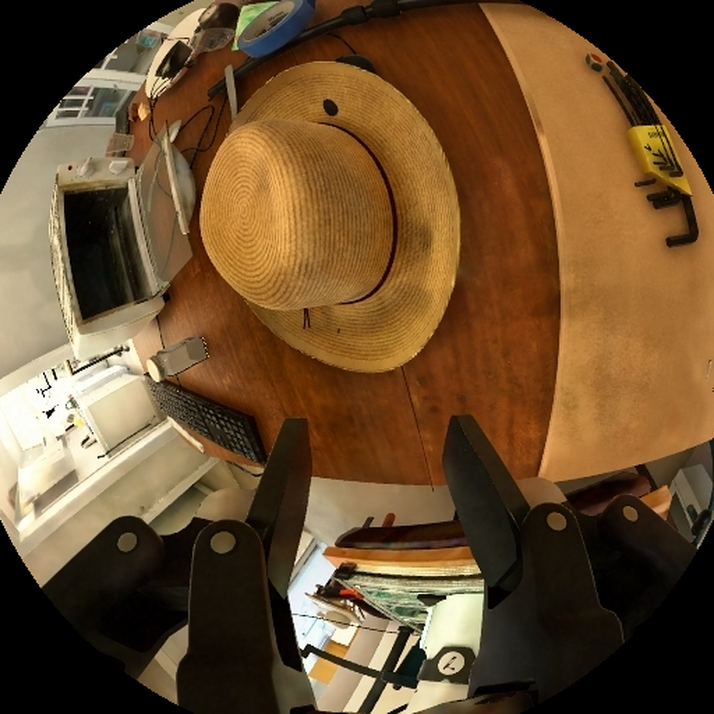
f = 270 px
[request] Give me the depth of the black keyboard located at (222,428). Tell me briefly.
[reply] Around 0.481m.
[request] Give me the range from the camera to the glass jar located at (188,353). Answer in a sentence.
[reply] That's 0.393m.
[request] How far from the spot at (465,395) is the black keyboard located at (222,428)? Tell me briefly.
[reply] Roughly 0.449m.
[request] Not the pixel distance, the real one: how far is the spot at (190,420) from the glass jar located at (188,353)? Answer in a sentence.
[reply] That's roughly 0.245m.
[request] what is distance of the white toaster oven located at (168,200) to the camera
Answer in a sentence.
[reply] It's roughly 0.295m from the lens.
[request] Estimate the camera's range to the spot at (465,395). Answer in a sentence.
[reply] That's 0.275m.
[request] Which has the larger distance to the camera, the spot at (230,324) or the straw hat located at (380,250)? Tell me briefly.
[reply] Probably the spot at (230,324).
